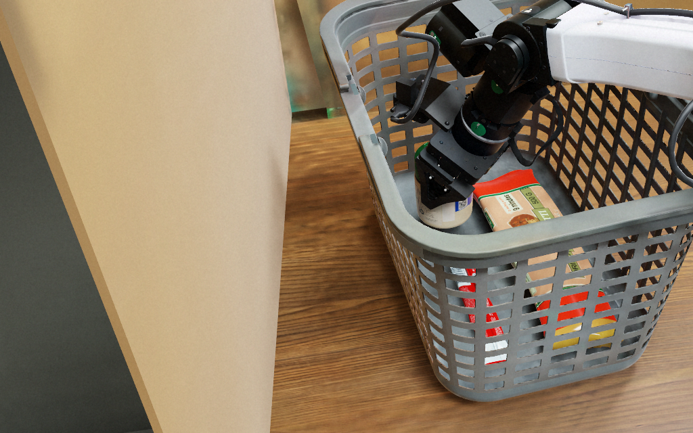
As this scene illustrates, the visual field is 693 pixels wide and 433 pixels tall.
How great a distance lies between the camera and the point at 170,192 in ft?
1.762

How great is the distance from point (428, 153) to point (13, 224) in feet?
5.832

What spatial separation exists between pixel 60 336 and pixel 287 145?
107.4 centimetres

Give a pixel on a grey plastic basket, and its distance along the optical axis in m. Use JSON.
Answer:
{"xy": [420, 266], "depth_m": 0.975}

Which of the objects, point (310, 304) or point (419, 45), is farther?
point (419, 45)

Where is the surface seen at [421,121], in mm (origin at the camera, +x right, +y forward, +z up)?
(81, 910, 103)

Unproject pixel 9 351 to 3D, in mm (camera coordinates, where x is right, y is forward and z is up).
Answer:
(-795, 1979, -319)

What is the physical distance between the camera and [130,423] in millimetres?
1790

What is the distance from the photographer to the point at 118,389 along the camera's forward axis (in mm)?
1861

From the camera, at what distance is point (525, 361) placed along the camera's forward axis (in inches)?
31.02

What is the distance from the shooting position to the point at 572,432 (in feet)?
2.699

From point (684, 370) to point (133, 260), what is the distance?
2.081 ft

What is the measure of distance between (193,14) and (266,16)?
0.443 m

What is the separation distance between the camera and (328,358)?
3.026ft

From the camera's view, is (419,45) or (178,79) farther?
(419,45)

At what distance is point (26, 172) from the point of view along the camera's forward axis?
2513 mm

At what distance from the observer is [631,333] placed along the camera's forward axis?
0.792 m

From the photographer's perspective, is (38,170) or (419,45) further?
(38,170)
